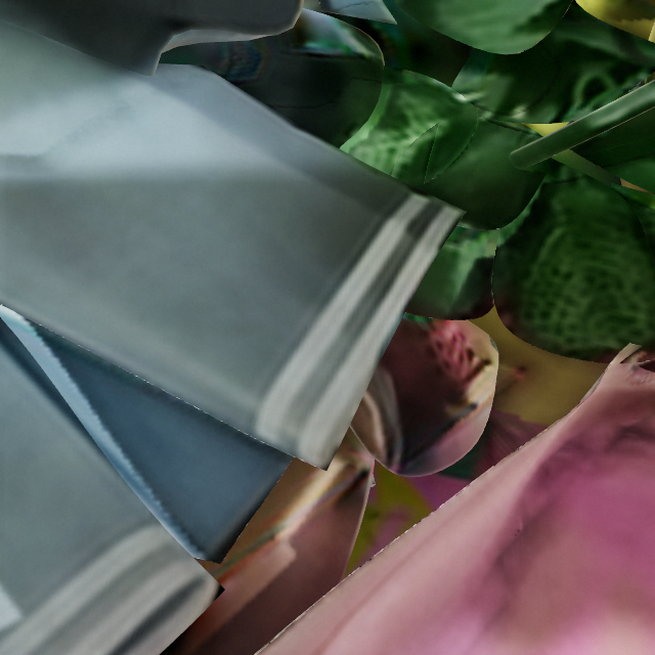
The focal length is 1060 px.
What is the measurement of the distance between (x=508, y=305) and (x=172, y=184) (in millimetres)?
86

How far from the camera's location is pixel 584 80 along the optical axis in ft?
0.71

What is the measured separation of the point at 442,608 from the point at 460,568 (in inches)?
0.42

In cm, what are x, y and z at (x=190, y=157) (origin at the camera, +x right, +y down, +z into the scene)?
(-2.2, -2.7, 16.9)

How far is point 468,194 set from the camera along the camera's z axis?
209 mm

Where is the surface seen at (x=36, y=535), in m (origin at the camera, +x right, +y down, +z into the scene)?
(-0.036, 0.025, 0.130)

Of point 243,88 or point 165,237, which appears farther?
point 243,88

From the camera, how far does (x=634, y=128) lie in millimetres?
227

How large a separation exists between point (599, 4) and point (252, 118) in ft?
0.46

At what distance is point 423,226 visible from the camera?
0.596 feet

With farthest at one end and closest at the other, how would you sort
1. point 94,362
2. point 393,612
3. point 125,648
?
point 393,612 > point 94,362 > point 125,648

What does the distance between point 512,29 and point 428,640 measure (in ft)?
0.39

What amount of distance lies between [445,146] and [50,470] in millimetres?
114

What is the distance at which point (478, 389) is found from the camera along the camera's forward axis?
0.25m

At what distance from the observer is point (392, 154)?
213mm

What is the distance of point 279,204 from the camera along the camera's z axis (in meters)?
0.17

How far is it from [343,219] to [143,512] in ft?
0.21

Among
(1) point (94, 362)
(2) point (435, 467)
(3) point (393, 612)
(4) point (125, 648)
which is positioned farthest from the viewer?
(2) point (435, 467)

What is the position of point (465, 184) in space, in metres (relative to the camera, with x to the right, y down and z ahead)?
(0.027, -0.028, 0.211)

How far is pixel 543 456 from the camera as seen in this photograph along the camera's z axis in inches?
9.76

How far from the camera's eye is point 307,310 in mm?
150

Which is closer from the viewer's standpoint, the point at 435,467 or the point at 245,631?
the point at 245,631

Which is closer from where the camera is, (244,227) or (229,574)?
(244,227)
